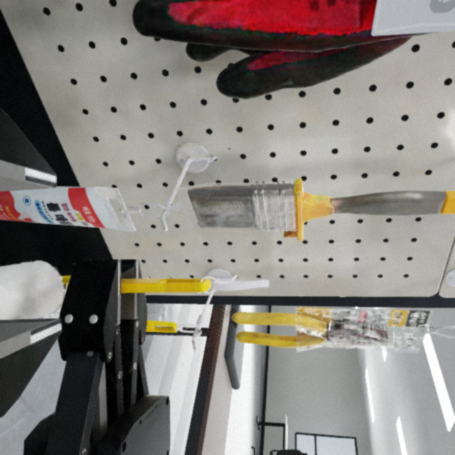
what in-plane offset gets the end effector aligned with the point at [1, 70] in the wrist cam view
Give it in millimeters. left: 187 and up: 186
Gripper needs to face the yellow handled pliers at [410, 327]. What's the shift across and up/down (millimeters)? right: 240 and down: 84
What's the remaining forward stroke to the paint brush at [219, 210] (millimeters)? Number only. 175
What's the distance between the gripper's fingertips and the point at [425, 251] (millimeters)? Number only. 415
